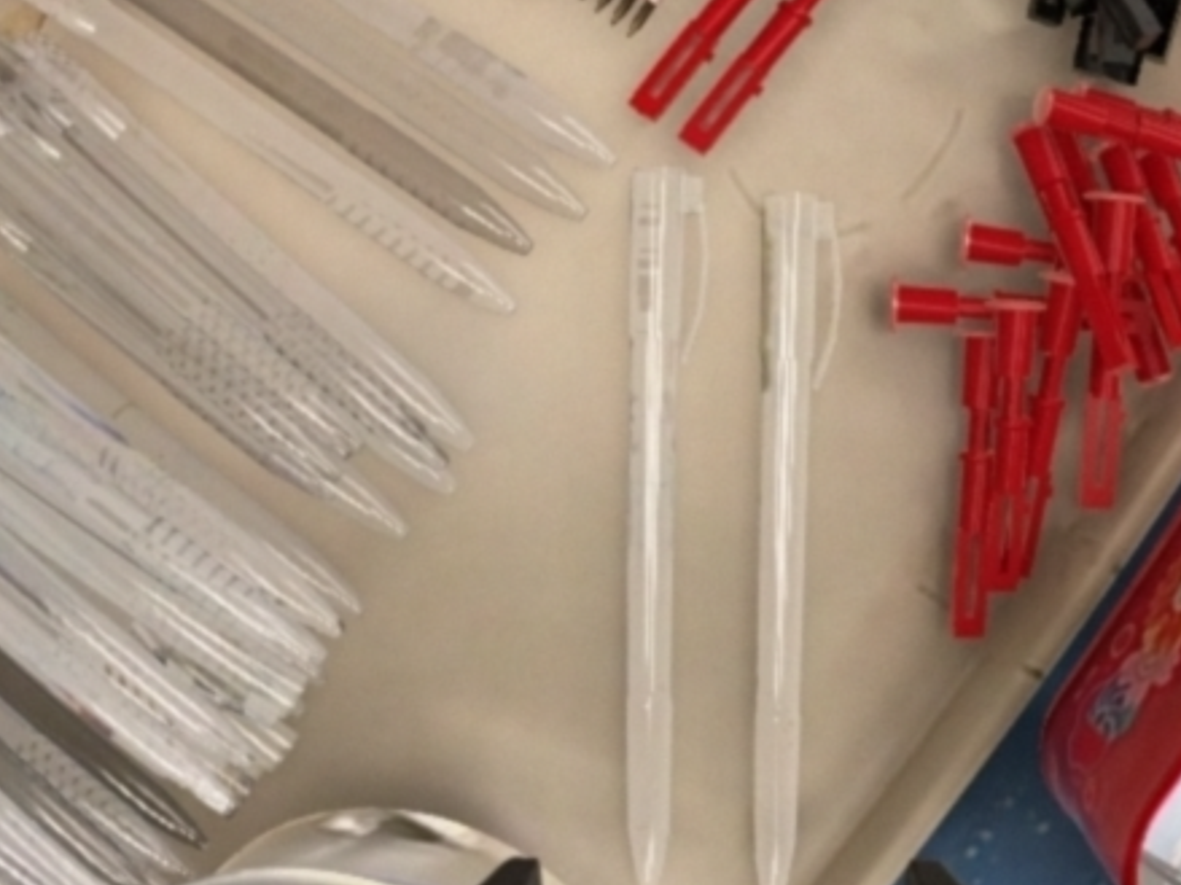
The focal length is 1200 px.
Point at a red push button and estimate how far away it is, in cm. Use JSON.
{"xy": [1012, 375], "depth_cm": 20.5}
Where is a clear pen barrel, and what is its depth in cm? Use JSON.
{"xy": [213, 533], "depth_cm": 20.6}
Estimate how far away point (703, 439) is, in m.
0.220
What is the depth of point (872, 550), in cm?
22.5
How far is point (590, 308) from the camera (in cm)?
21.5
